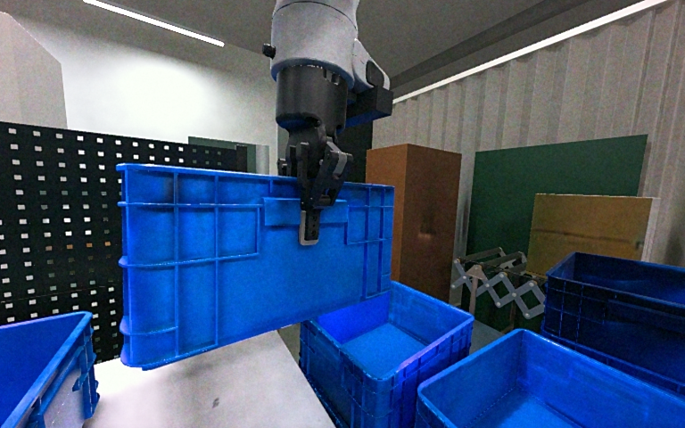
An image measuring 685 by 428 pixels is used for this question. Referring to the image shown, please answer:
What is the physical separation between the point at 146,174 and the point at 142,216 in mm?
33

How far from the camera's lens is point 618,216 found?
2.862 ft

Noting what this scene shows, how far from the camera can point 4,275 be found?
1.941 ft

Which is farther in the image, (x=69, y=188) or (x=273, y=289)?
(x=69, y=188)

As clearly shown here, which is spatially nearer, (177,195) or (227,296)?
(177,195)

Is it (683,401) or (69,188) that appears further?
(69,188)

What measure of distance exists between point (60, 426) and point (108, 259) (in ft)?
1.765

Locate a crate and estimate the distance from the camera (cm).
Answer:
(241, 283), 22.8 cm

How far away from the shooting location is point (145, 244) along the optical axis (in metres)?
0.183

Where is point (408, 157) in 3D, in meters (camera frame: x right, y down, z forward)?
(0.348, -0.297, 1.219)

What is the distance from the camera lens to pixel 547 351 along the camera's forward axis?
1.855 feet

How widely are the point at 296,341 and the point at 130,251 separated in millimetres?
1834

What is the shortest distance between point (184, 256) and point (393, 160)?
1.208m

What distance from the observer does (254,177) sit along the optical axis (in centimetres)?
22.2

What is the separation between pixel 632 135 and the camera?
1.143 metres

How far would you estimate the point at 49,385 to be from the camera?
28.6 centimetres

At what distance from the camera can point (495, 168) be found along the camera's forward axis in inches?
65.14

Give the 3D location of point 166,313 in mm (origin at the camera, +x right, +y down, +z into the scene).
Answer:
(-147, 83, 194)
